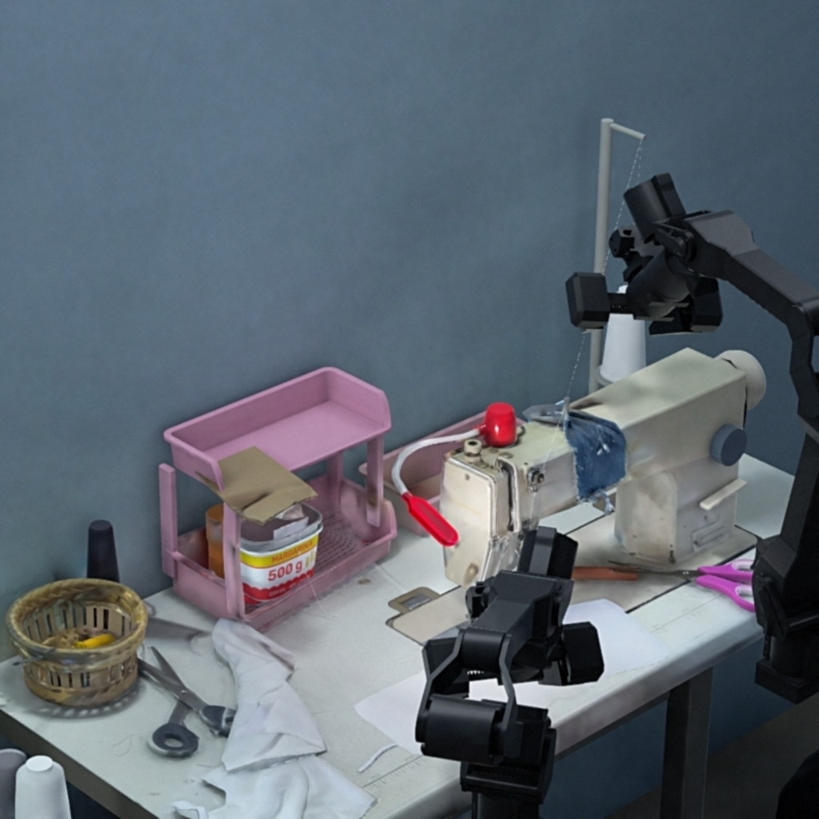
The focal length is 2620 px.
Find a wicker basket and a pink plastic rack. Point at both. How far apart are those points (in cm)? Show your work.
Wicker basket: pixel (114, 678), depth ≈ 290.4 cm
Pink plastic rack: pixel (304, 409), depth ≈ 316.6 cm
Offset in the image plane ≈ 35.8 cm
Depth offset = 316.6 - 290.4 = 26.2 cm
Straight-line distance = √(offset in the image plane² + depth offset²) = √(35.8² + 26.2²) = 44.4 cm
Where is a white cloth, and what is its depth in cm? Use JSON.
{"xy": [264, 705], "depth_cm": 285.0}
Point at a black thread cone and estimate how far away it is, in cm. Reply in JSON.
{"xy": [99, 556], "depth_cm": 298.1}
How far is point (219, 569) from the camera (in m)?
3.114
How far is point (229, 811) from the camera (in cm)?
271.8
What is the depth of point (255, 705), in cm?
284.7
